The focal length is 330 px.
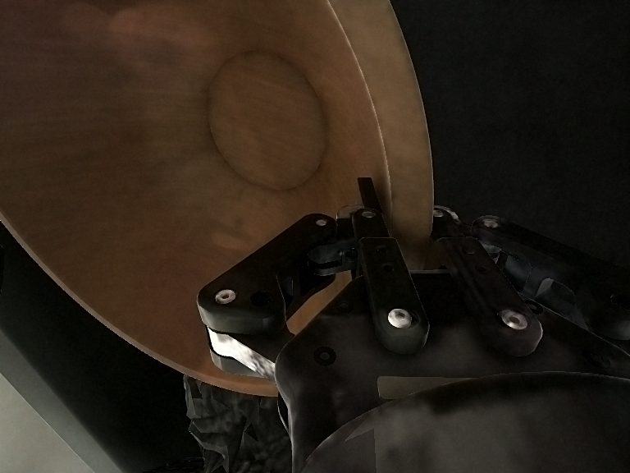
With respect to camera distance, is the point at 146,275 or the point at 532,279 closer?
the point at 532,279

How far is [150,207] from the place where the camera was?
0.302 metres

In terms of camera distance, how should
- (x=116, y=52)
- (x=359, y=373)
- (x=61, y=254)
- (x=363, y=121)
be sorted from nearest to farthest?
(x=359, y=373)
(x=363, y=121)
(x=116, y=52)
(x=61, y=254)

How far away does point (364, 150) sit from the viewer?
19.2cm

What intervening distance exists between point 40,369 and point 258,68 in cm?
34.8

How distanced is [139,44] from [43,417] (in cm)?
43.6

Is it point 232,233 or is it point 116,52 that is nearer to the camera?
point 116,52

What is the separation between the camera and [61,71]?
0.231 m

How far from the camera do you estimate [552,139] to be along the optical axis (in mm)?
246

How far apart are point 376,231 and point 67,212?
0.271 metres

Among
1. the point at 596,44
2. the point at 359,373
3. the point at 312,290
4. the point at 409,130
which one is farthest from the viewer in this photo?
the point at 596,44

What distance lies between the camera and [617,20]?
204 mm

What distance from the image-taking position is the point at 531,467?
3.4 centimetres

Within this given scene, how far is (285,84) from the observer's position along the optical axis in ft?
0.852

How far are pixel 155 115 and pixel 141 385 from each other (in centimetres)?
30.8

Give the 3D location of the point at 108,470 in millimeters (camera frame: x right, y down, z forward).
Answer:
(-259, 293, 415)

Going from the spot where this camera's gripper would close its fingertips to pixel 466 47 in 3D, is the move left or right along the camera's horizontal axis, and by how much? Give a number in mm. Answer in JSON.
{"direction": "right", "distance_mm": 74}

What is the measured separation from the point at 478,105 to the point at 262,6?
0.558 feet

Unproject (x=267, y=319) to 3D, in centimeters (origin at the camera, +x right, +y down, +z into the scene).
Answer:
(-1.2, 2.1, 8.3)

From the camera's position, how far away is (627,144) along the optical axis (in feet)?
0.760

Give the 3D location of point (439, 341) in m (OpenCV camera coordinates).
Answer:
(0.029, 0.025, 0.078)

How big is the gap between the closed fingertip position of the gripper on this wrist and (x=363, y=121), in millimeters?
41

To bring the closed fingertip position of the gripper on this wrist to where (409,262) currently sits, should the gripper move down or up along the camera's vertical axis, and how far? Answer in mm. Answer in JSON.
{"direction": "down", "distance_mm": 31}

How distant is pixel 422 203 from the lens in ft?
0.359

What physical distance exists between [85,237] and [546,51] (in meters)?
0.374

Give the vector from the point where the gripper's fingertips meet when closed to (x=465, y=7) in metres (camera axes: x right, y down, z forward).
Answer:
(0.069, -0.135, 0.056)

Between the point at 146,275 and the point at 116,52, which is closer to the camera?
the point at 116,52
